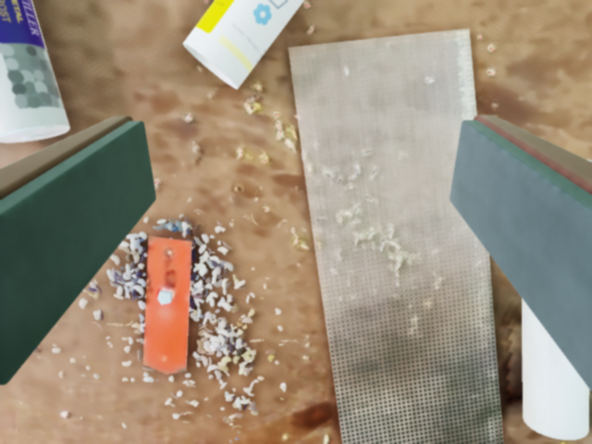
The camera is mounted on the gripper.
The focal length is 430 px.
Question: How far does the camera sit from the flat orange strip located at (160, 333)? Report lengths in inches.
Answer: 13.5in

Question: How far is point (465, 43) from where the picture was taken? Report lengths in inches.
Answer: 13.3in

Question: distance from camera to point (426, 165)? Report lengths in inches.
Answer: 13.6in

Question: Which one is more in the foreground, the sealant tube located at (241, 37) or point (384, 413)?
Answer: the sealant tube located at (241, 37)

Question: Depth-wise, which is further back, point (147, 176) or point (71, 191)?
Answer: point (147, 176)

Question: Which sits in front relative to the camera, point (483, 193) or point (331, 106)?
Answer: point (483, 193)

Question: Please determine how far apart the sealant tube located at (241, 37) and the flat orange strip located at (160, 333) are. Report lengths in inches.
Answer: 9.0in

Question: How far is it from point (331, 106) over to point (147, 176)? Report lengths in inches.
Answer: 10.1in

